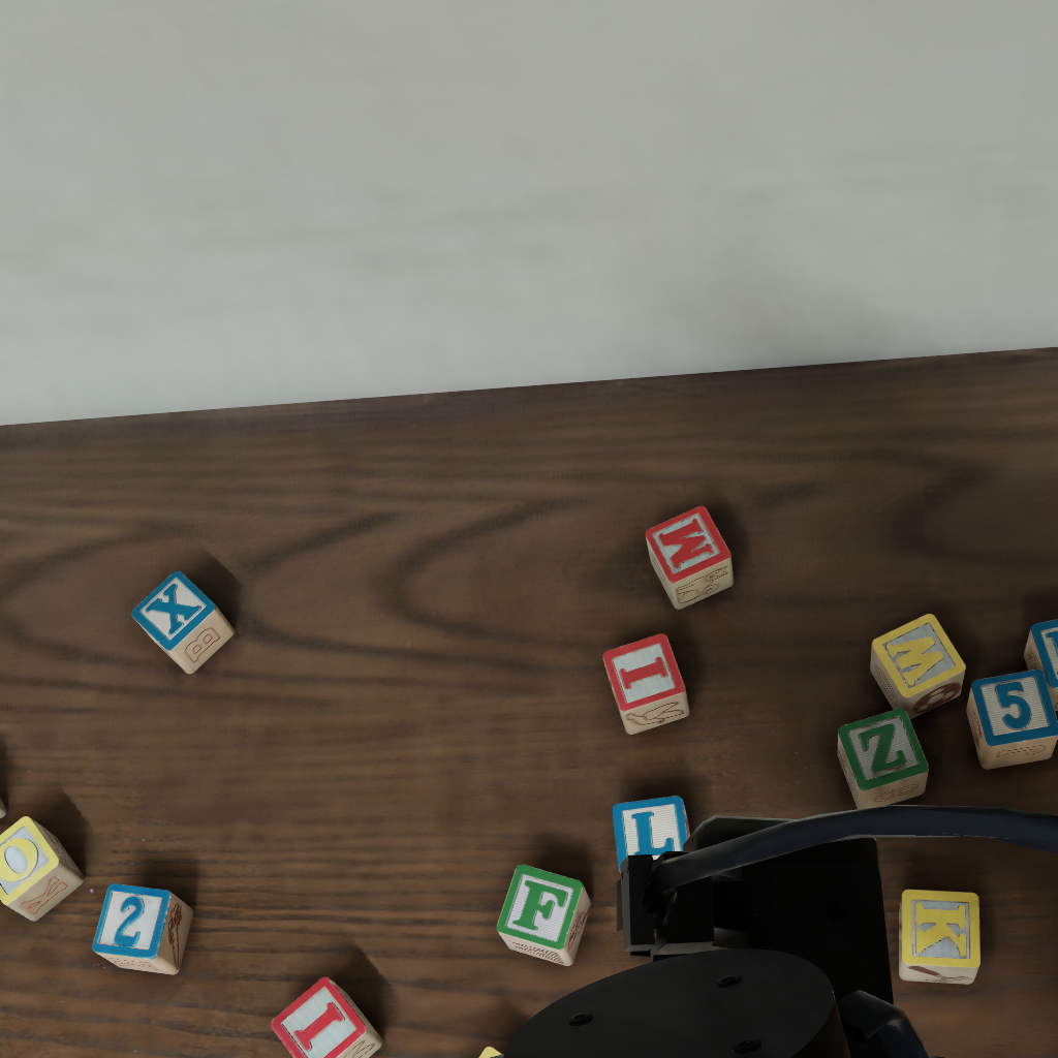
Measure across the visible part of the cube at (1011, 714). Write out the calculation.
Physical size ~ 4.0 cm
Edges: (1004, 674), (1020, 763)
Apparent size = sqrt((1020 - 1004)**2 + (763 - 674)**2) = 90 px
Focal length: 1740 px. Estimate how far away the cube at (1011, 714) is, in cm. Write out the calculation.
Distance = focal length * physical size / apparent size = 1740 * 4.0 / 90 = 77.3 cm
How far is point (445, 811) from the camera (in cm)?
77.1
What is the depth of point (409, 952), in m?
0.745
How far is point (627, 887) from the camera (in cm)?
35.9
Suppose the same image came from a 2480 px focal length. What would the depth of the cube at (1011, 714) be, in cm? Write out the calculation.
Distance = focal length * physical size / apparent size = 2480 * 4.0 / 90 = 110.2 cm
